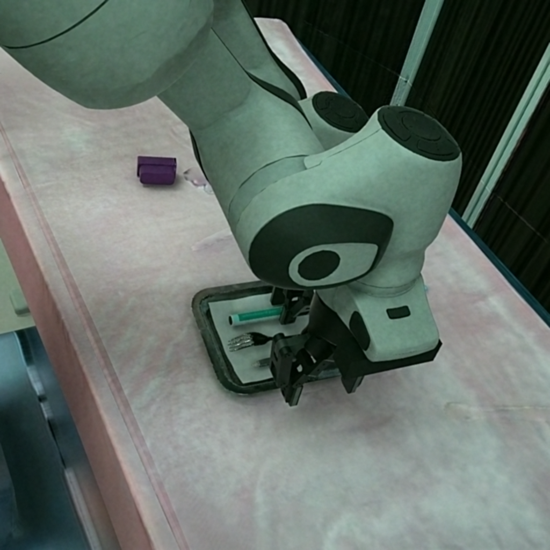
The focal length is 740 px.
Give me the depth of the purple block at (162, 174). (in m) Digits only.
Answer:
1.207
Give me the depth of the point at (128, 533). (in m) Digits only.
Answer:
0.934
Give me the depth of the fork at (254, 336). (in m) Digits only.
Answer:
1.015
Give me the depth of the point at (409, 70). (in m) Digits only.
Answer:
1.954
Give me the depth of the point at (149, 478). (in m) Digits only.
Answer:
0.875
